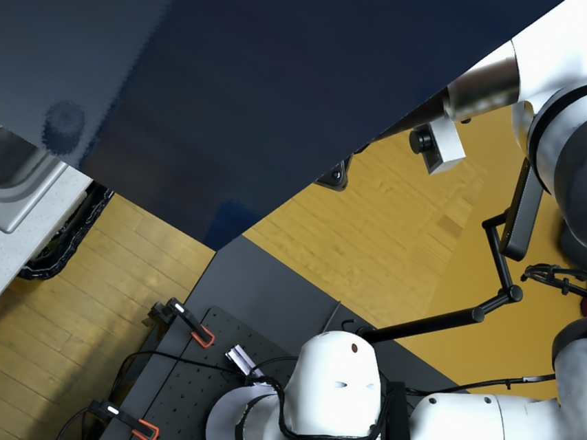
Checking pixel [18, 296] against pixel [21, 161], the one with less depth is pixel [21, 161].
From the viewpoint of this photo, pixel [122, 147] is 48 cm away.
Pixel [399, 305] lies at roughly 234 cm from the camera.
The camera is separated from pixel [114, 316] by 194 cm.
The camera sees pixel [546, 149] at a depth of 47 cm.
